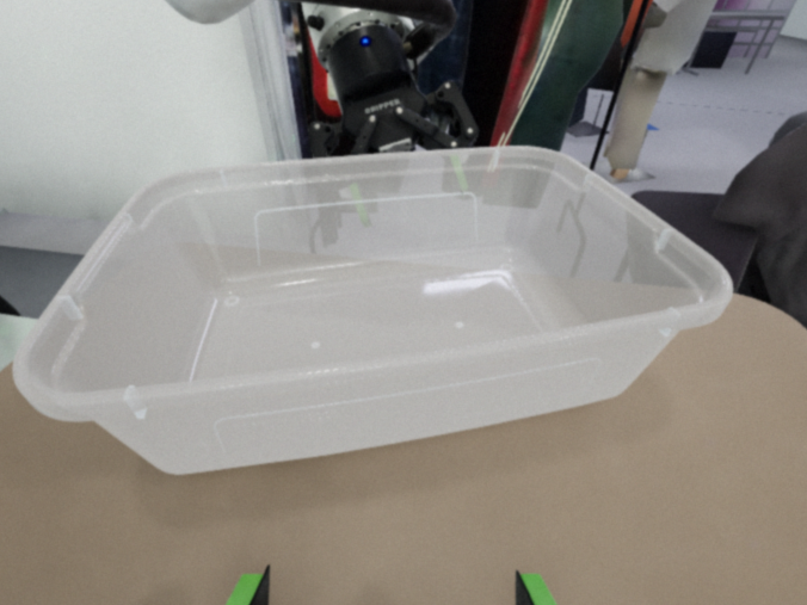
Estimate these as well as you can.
[INFO] tool-frame planar end effector move to the white translucent box at 202,259: left: 15.8 centimetres / up: 14.1 centimetres
[INFO] gripper advance to level with the white translucent box at 202,259: 15.9 centimetres
[INFO] wrist frame vert delta from the tool axis to the spot at 681,588: down: 2.7 centimetres
[INFO] sideways offset of the spot at 533,541 from fingertips: right: 7.0 centimetres
[INFO] planar fingertip move to the spot at 336,465: left: 3.3 centimetres / up: 1.1 centimetres
